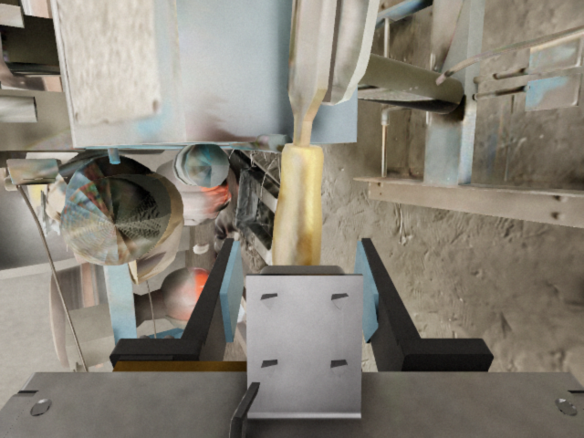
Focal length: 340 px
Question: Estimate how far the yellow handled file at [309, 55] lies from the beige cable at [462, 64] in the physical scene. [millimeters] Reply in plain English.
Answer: approx 587 millimetres

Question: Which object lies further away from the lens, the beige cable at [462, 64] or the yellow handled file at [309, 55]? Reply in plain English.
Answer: The beige cable sits farther back.

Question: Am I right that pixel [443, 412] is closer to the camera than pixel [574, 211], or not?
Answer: Yes.

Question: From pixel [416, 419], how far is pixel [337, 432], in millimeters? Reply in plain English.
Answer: ~20 millimetres

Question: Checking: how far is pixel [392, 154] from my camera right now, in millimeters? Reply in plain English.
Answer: Maybe 1115 millimetres.

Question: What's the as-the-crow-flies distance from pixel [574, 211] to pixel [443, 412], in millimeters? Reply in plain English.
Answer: It comes to 723 millimetres.

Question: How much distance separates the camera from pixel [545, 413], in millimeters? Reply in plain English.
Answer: About 84 millimetres from the camera.

